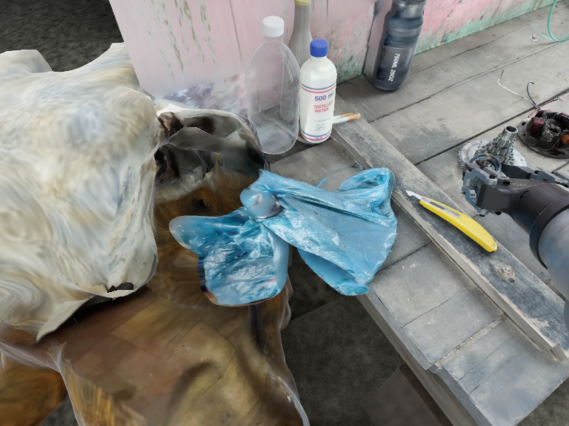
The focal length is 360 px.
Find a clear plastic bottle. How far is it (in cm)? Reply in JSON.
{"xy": [284, 75], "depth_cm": 55.9}
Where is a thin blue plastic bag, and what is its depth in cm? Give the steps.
Position in the image: (350, 219)
Opposite edges: (179, 244), (397, 224)
Span in the image = sqrt((397 - 179)^2 + (244 - 224)^2) = 219 px
Physical span ≈ 34.4 cm
Depth = focal length * physical span / span in the image = 360 * 34.4 / 219 = 56.5 cm
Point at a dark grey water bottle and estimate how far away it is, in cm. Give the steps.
Position in the image: (394, 73)
Opposite edges: (388, 88), (406, 7)
Span in the image = sqrt((406 - 388)^2 + (88 - 7)^2) = 83 px
Physical span ≈ 16.6 cm
Depth = focal length * physical span / span in the image = 360 * 16.6 / 83 = 72.0 cm
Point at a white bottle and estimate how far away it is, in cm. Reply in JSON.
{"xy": [320, 110], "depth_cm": 64.2}
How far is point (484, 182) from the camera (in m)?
0.350
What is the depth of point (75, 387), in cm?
63.4
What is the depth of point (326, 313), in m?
1.051
